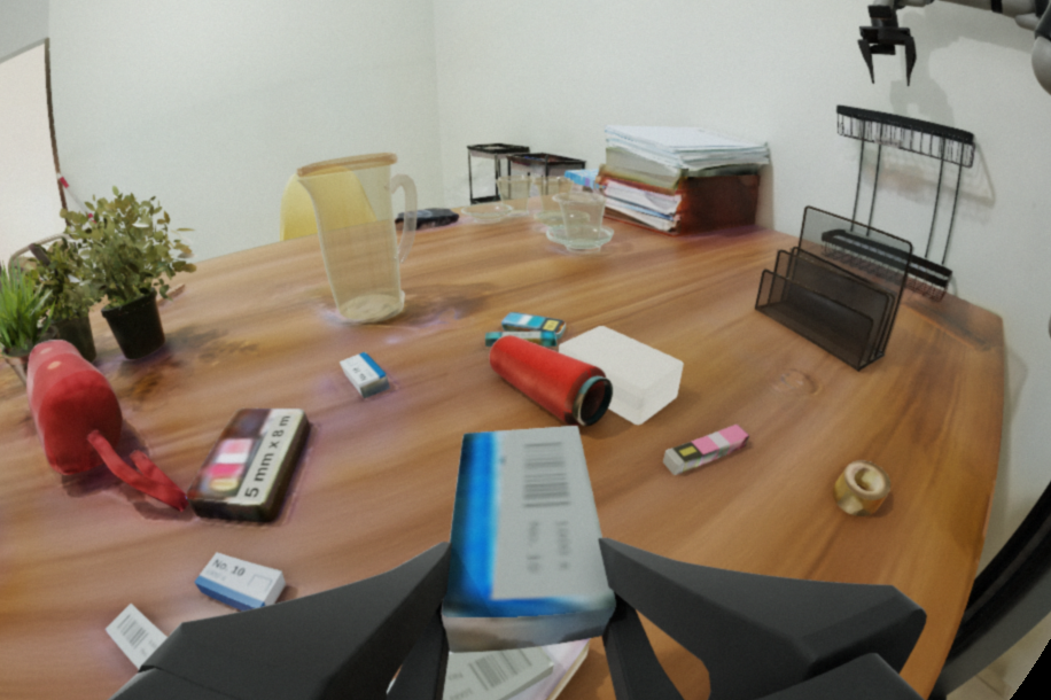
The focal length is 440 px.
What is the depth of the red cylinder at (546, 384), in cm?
36.0
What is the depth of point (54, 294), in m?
0.386
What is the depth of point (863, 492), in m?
0.214
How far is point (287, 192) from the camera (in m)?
1.596
